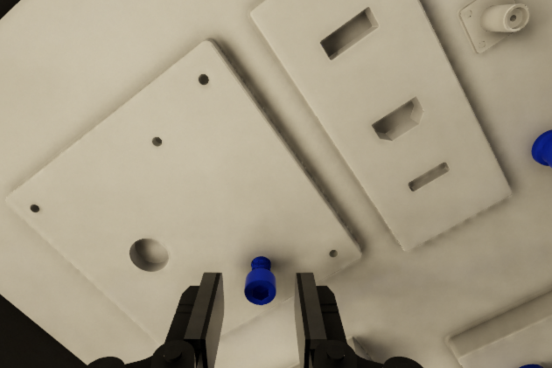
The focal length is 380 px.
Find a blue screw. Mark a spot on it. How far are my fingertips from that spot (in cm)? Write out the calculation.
Where the fingertips would meet: at (258, 301), depth ≈ 14.9 cm
Blue screw: at (256, 285), depth ≈ 15.2 cm
Ahead = object depth − fingertip depth = 15.2 − 14.9 = 0.3 cm
Right of the fingertips ≈ -0.1 cm
Down from the fingertips ≈ -0.6 cm
Distance = √(ahead² + right² + down²) = √(0.3² + (-0.1)² + (-0.6)²) = 0.7 cm
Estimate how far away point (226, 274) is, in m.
0.174
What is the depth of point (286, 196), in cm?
15.8
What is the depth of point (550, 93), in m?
0.149
